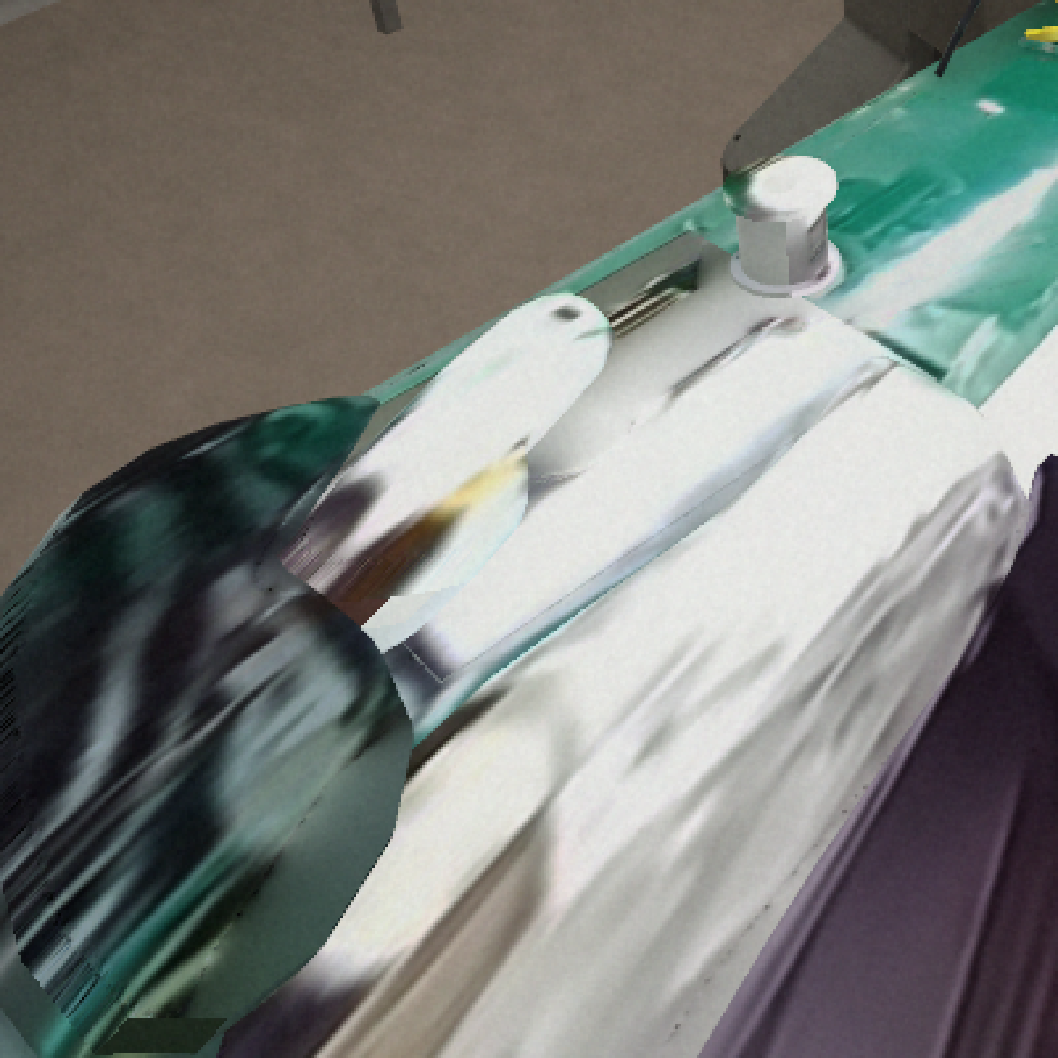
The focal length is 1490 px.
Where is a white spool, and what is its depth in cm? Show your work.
Pixel: (795, 249)
Opposite edges: (777, 155), (786, 298)
Apparent size = sqrt((786 - 777)^2 + (298 - 155)^2) = 143 px
Actual size: about 9.5 cm
Distance = focal length * actual size / apparent size = 1490 * 9.5 / 143 = 99.0 cm
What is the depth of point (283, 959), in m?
0.636
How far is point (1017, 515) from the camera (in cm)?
79.1
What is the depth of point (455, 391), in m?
0.883
